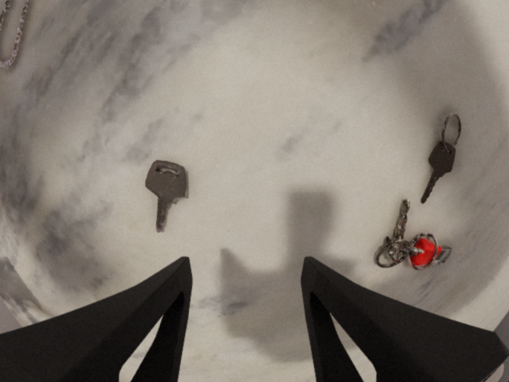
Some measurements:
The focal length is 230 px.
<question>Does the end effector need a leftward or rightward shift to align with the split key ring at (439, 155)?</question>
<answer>right</answer>
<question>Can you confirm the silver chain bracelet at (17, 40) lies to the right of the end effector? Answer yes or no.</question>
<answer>No.</answer>
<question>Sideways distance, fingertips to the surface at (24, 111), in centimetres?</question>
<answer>left: 15.4</answer>
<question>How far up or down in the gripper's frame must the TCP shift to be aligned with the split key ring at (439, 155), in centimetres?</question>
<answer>up: 4.0</answer>
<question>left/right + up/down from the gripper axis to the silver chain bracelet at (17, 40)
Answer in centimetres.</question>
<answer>left: 15.9, up: 12.5</answer>
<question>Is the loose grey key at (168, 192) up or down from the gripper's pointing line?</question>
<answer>up</answer>
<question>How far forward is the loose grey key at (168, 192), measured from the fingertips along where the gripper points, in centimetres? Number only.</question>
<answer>4.0</answer>
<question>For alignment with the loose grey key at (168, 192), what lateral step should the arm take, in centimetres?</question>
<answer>left: 4.2</answer>
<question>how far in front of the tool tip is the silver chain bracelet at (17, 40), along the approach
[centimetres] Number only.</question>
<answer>3.6</answer>
